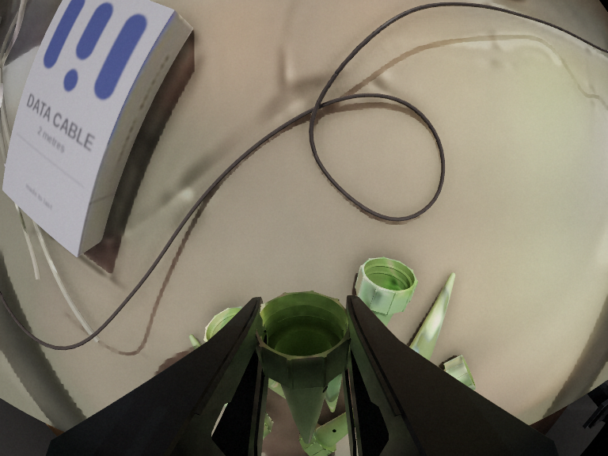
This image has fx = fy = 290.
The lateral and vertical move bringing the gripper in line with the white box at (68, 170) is 4.8 inches to the left and 1.8 inches up.
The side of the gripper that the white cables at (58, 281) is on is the left.
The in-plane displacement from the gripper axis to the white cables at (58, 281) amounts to 6.9 inches to the left and 1.3 inches down.
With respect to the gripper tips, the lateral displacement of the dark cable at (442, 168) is 3.0 inches to the right.
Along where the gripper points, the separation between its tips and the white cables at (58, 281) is 1.7 inches.
